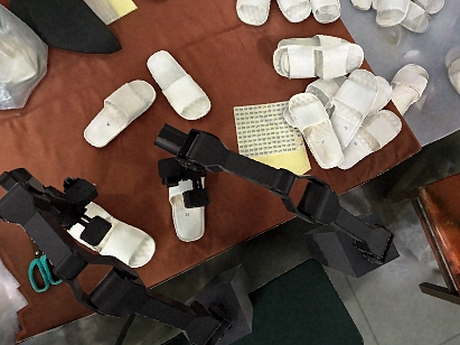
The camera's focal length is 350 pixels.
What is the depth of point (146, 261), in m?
0.912
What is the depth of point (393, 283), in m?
1.722
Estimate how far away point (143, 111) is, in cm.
102.6
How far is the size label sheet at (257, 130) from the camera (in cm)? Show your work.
Real span ~ 16.4 cm
Edge pixels: (237, 133), (292, 126)
Span in pixels = sqrt((292 - 237)**2 + (133 - 126)**2) = 55 px
Depth = focal length * real span / span in pixels = 350 * 16.4 / 55 = 104.4 cm
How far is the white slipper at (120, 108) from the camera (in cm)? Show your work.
Real span ~ 23.6 cm
Edge pixels: (86, 139), (149, 84)
Span in pixels = sqrt((149 - 86)**2 + (139 - 84)**2) = 84 px
Depth = focal length * real span / span in pixels = 350 * 23.6 / 84 = 98.3 cm
